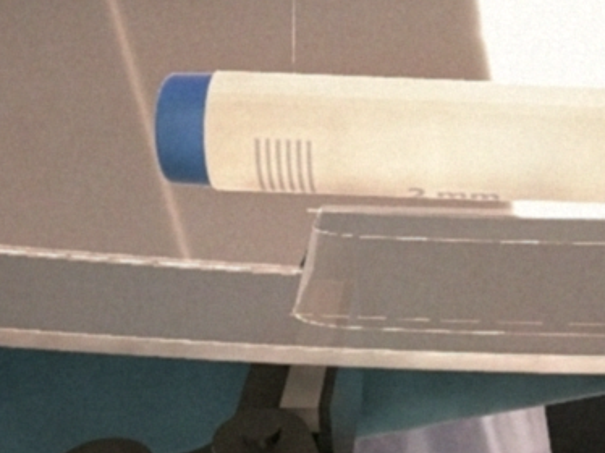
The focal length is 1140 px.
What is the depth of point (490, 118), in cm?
16.6
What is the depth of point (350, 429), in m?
0.172
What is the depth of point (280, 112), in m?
0.166
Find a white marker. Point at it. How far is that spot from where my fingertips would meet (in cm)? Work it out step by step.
Where the fingertips would meet: pixel (511, 343), depth ≈ 18.3 cm
White marker: pixel (539, 143), depth ≈ 16.6 cm
Forward = object depth − fingertip depth = 16.6 − 18.3 = -1.7 cm
Right of the fingertips ≈ 0.3 cm
Down from the fingertips ≈ -3.0 cm
Total distance = √(forward² + right² + down²) = √((-1.7)² + 0.3² + (-3.0)²) = 3.5 cm
